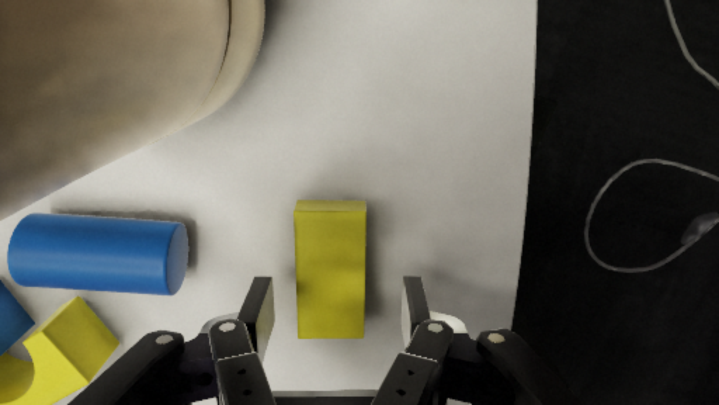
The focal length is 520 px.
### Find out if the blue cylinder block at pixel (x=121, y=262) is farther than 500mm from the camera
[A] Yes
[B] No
B

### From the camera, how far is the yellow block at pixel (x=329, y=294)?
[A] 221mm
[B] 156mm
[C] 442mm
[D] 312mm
A

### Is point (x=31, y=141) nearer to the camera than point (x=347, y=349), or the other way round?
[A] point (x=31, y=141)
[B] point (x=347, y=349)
A

